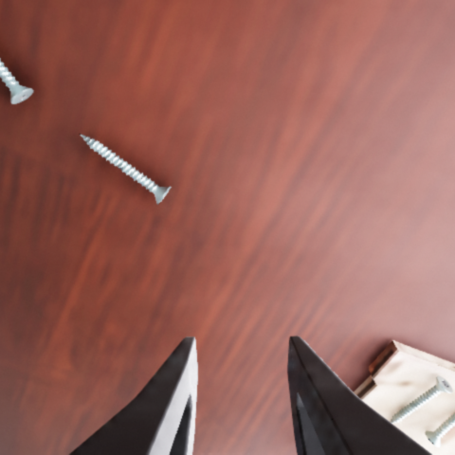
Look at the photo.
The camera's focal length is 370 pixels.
To aim the arm at the spot at (421, 71), jog it 5 cm right and 7 cm up.
In the wrist camera frame, the gripper points at the spot at (39, 45) by going up.
Horizontally, the spot at (39, 45) is offset from the gripper to the left.
